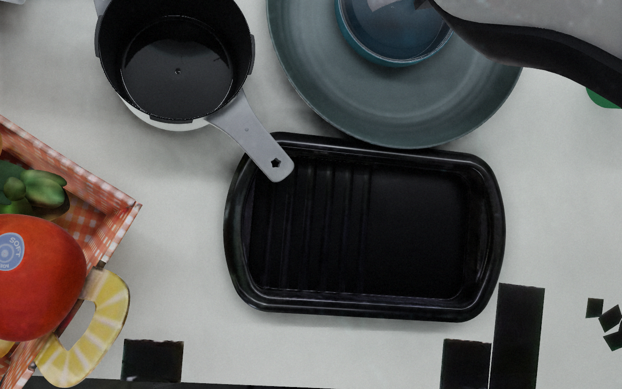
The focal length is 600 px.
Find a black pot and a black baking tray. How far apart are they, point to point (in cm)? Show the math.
Black pot: pixel (186, 79), depth: about 53.0 cm
Black baking tray: pixel (426, 206), depth: about 57.1 cm
Gap in the image plane: about 24.7 cm
Depth gap = 57.1 - 53.0 = 4.1 cm
Straight-line distance = sqrt(gap in the image plane^2 + depth gap^2) = sqrt(24.7^2 + 4.1^2) = 25.0 cm
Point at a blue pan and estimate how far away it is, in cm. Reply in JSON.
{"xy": [349, 38], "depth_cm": 54.0}
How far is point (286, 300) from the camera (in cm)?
51.0
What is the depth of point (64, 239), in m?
0.390
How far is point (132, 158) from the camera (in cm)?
52.0
